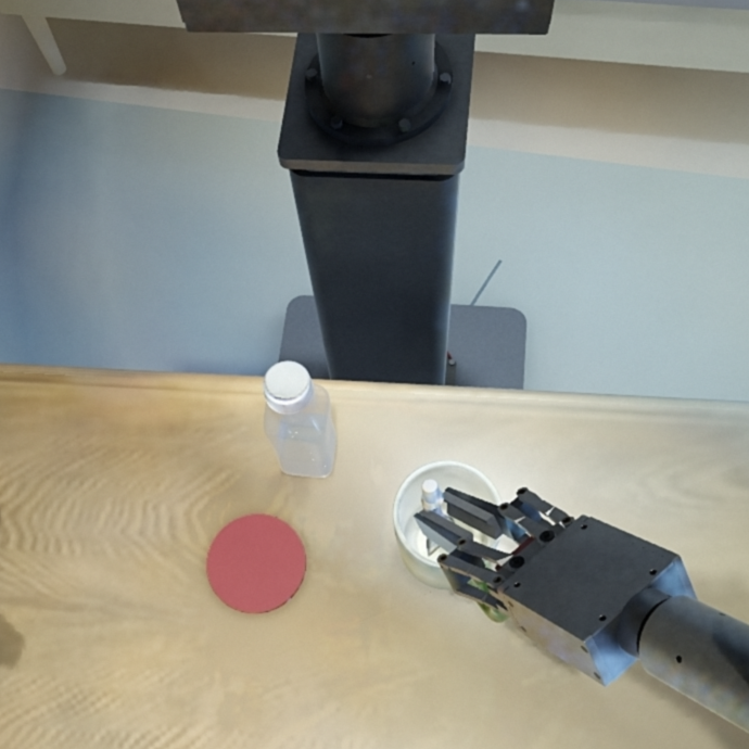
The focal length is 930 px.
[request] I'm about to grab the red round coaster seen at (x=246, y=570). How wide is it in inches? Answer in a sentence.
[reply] Measured across, the red round coaster seen at (x=246, y=570) comes to 3.5 inches.
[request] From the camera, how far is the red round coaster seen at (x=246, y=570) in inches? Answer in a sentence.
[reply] The distance between the lens and the red round coaster seen at (x=246, y=570) is 32.7 inches.
